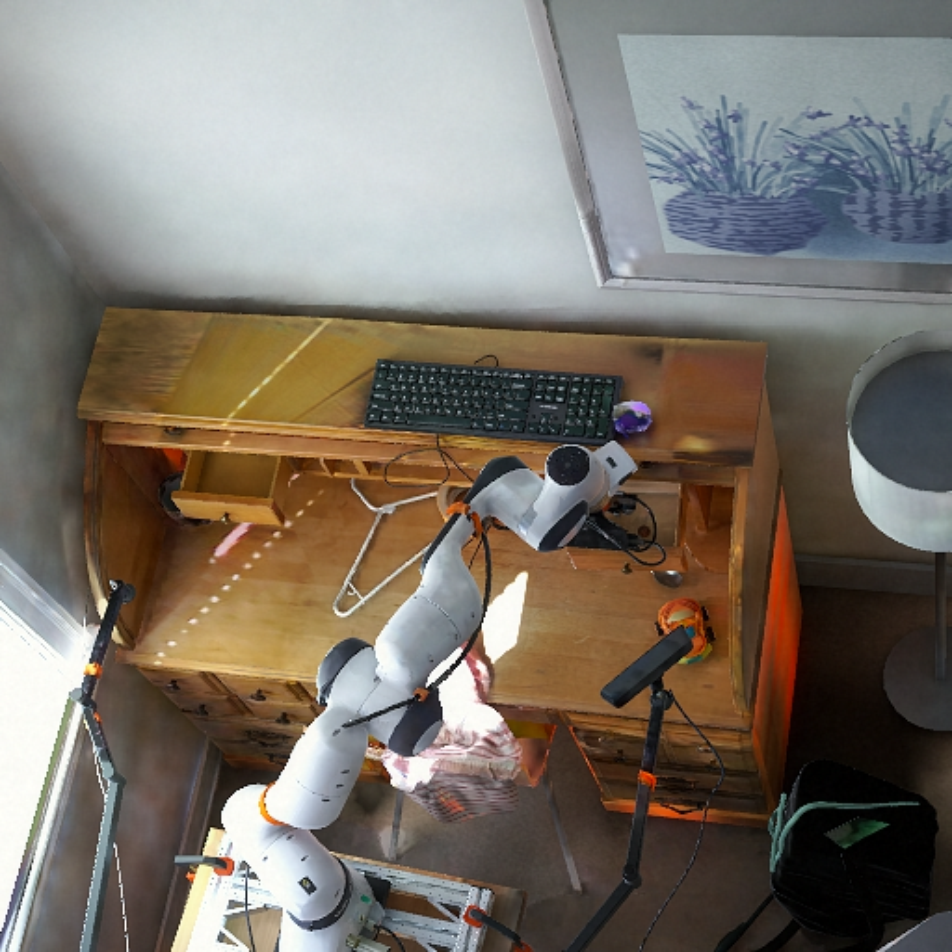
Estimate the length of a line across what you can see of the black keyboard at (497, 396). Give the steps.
True size ≈ 43.6 cm
Endpoints: (372, 387), (613, 406)
Size in pixels = √((613 − 372)² + (406 − 387)²) = 242 px
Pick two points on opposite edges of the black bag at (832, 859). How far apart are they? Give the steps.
True size ≈ 31.2 cm
Endpoints: (771, 853), (933, 869)
Size in pixels = √((933 − 771)² + (869 − 853)²) = 163 px
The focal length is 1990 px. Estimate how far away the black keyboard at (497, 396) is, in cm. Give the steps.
Depth = focal length × true size / size in pixels = 1990 × 43.6 / 242 = 358.5 cm
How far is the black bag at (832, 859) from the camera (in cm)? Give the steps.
Depth = focal length × true size / size in pixels = 1990 × 31.2 / 163 = 380.9 cm
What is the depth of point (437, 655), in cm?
305.8
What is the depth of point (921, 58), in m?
2.707
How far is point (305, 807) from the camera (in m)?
3.101
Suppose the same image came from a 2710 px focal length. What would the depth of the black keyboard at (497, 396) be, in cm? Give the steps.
Depth = focal length × true size / size in pixels = 2710 × 43.6 / 242 = 488.2 cm
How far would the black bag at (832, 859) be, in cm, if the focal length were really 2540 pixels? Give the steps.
Depth = focal length × true size / size in pixels = 2540 × 31.2 / 163 = 486.2 cm
